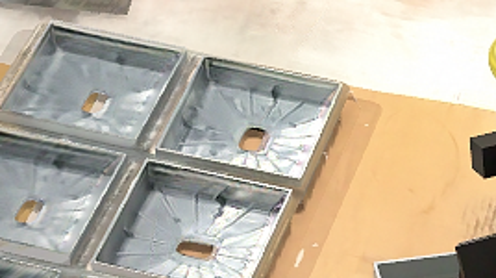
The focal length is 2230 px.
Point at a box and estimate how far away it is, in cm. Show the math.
Location: (223, 84)
Edge pixels: (177, 105), (323, 135)
Span in the image = √((323 − 177)² + (135 − 105)²) = 149 px
Physical span ≈ 13.6 cm
Distance = focal length × physical span ÷ span in the image = 2230 × 13.6 ÷ 149 = 203.5 cm
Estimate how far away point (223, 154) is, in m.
1.961
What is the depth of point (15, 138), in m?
1.936
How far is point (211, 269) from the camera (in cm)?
186.1
